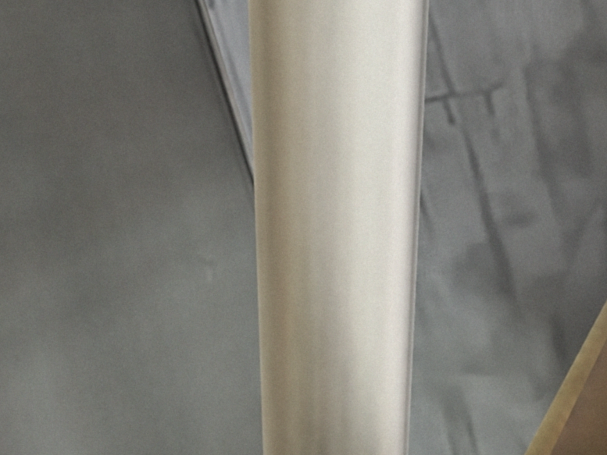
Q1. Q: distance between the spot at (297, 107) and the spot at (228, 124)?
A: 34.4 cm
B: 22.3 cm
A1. A

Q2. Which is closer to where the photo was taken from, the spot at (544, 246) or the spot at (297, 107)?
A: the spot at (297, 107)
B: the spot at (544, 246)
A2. A

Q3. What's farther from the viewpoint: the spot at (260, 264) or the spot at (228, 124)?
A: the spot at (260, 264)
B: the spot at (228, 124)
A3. B

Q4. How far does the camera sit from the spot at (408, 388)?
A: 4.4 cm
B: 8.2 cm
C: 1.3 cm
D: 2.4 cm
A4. B

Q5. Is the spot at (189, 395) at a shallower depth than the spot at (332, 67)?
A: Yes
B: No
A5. B

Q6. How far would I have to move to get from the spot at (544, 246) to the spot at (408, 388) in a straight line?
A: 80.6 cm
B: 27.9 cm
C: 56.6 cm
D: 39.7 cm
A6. B

